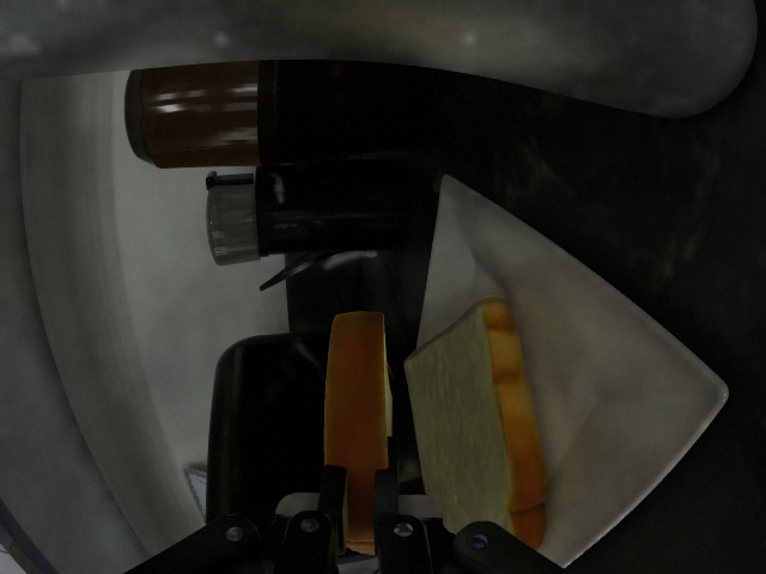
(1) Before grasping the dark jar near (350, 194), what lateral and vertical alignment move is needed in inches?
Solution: 0.8 to the left and 3.7 up
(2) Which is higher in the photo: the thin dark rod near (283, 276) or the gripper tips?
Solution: The thin dark rod near (283, 276)
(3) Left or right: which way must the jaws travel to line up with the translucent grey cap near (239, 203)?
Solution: left
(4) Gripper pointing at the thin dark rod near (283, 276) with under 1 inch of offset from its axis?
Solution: Nope
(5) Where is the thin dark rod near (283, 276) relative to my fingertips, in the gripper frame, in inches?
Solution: 3.5 to the left, 0.6 up and 9.3 forward
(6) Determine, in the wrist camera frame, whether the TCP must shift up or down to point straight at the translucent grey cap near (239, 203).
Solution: up
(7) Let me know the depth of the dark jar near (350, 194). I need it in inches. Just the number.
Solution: 12.2
